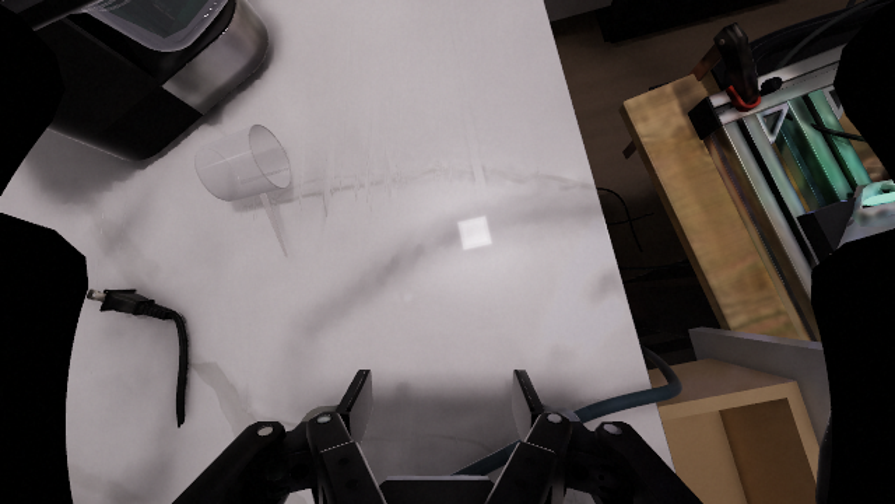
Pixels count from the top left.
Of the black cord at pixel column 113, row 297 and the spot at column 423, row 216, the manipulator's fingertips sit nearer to the spot at column 423, row 216.
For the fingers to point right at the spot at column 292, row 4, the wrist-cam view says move up.
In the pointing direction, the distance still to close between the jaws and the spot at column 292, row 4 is 17 cm.
